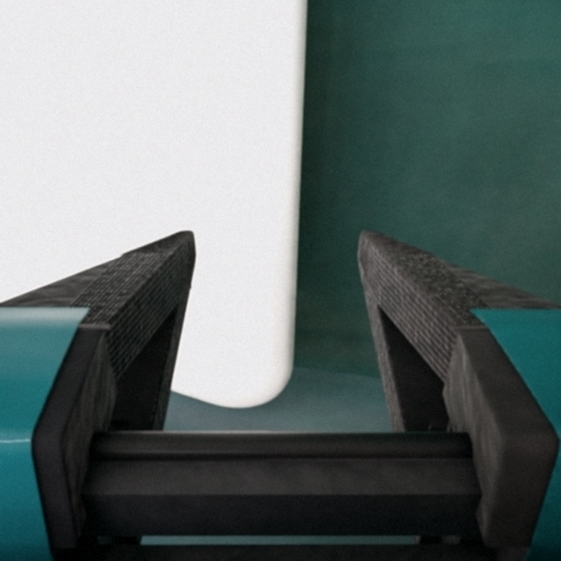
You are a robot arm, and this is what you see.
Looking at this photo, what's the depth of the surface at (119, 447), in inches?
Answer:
3.4
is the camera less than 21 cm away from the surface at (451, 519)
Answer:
yep
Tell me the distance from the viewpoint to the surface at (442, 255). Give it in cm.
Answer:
22.9
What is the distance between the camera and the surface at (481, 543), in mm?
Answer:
108
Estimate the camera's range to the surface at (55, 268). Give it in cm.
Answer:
29.7
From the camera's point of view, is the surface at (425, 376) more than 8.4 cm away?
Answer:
yep
